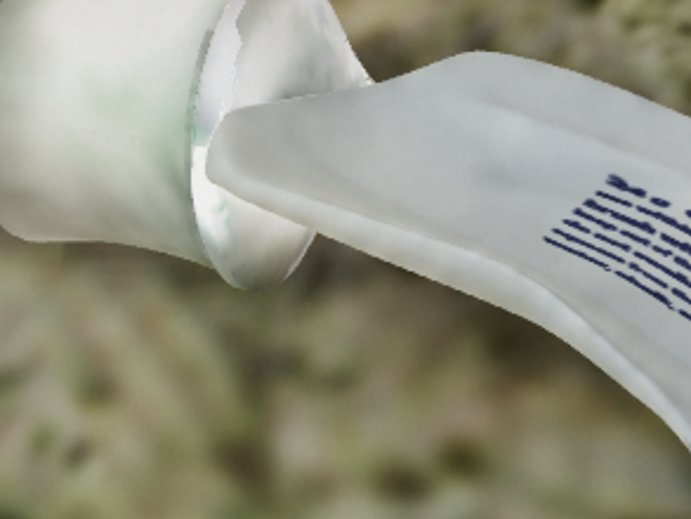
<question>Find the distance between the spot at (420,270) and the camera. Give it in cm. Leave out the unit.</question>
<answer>34.1</answer>
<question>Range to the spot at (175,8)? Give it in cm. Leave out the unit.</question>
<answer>36.2</answer>
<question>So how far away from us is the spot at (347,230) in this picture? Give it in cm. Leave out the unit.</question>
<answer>34.1</answer>
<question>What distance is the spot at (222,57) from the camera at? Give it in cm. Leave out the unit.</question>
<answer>35.4</answer>
